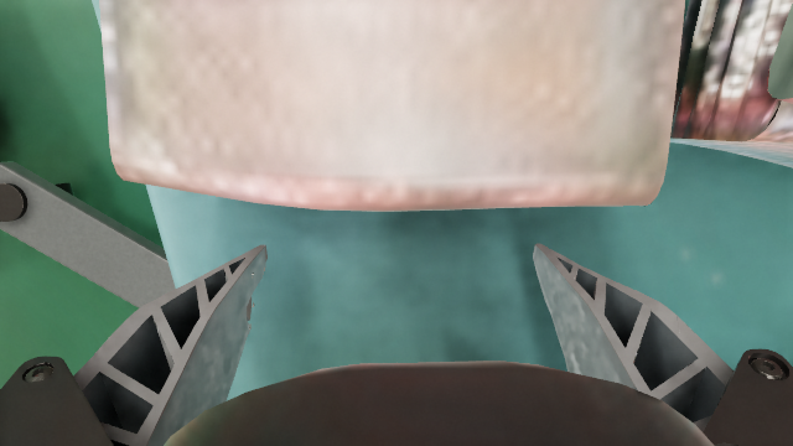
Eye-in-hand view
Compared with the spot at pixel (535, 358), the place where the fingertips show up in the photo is higher.
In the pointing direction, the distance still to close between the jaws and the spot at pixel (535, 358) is 26 mm.
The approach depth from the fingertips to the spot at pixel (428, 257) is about 43 mm.
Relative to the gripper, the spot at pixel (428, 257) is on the right.
